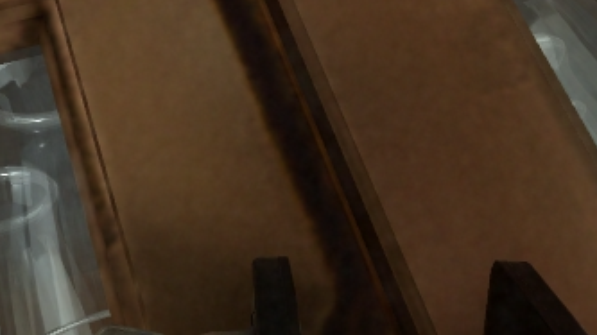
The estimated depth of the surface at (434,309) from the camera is twenty centimetres.
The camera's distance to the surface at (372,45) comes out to twenty-three centimetres.
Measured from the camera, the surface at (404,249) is twenty-one centimetres away.
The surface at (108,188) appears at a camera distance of twenty-one centimetres.
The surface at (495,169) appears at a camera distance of twenty-two centimetres.
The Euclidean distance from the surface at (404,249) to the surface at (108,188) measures seven centimetres.
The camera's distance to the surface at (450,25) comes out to twenty-four centimetres.
